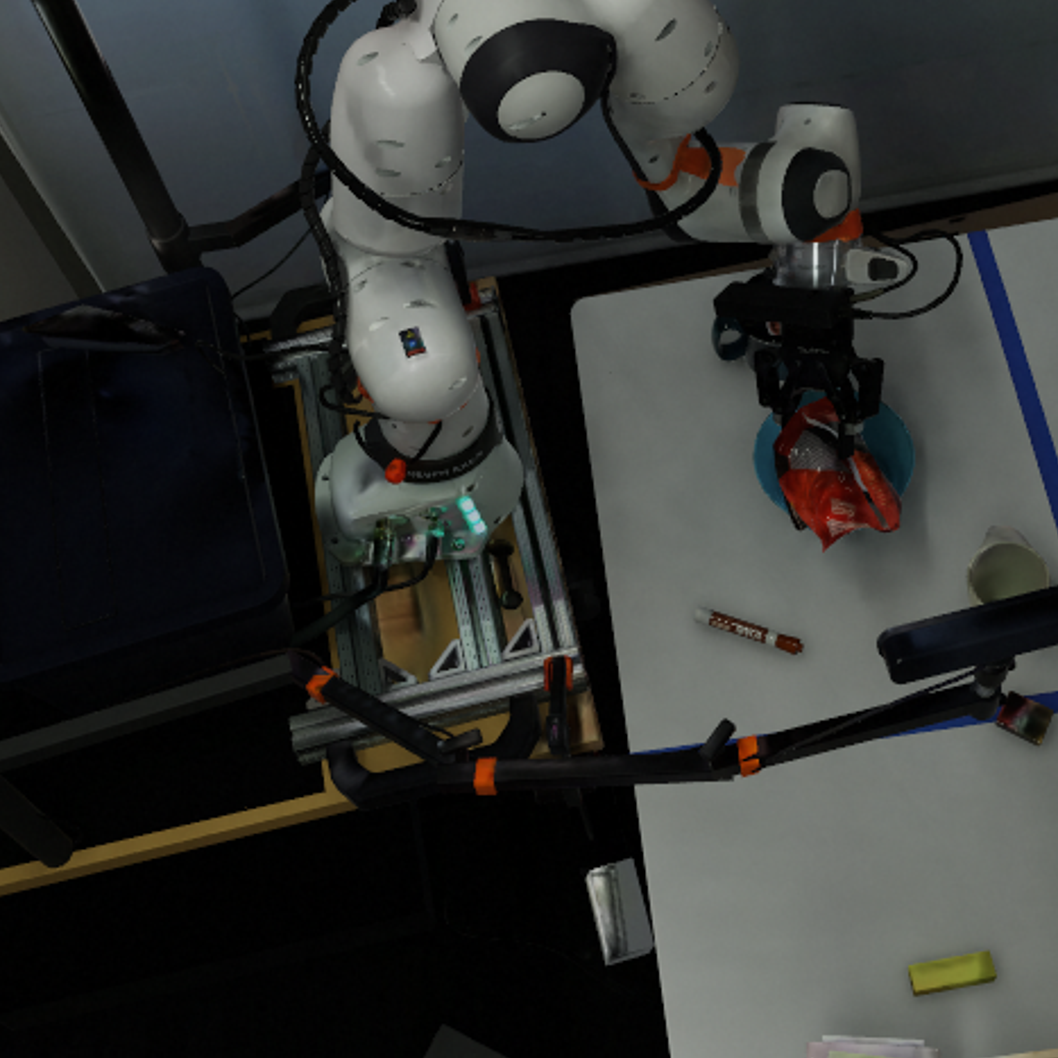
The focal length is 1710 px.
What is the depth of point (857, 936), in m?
1.659
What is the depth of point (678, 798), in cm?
175.8
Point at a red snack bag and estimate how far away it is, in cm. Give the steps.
Position in the image: (862, 490)
Opposite edges: (790, 421), (858, 529)
Size in the image = sqrt((858 - 790)**2 + (529 - 421)**2) = 128 px
Physical size ~ 12.9 cm
Distance from the camera = focal length * physical size / size in the image = 1710 * 12.9 / 128 = 172.3 cm
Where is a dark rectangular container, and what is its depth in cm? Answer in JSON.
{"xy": [53, 517], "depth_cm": 170.9}
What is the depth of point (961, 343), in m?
2.017
